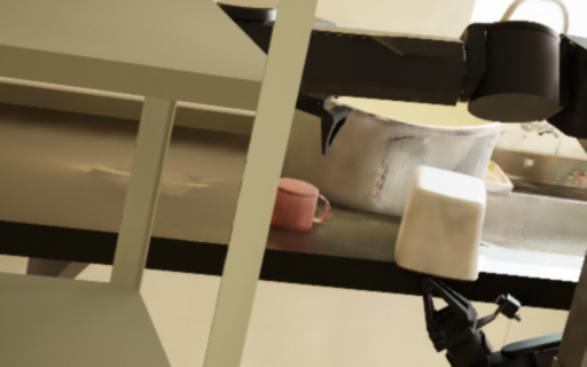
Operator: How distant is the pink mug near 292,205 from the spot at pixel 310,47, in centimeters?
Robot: 48 cm
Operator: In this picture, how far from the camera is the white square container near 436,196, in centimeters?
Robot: 222 cm
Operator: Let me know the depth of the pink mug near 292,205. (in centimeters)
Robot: 230 cm
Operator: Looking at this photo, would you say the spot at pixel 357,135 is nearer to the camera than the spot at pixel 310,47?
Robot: nope
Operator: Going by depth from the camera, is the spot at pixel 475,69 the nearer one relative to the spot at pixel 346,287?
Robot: yep
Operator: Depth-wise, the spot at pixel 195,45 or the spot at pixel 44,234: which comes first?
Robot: the spot at pixel 195,45
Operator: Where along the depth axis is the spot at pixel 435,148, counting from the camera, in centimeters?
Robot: 246 cm
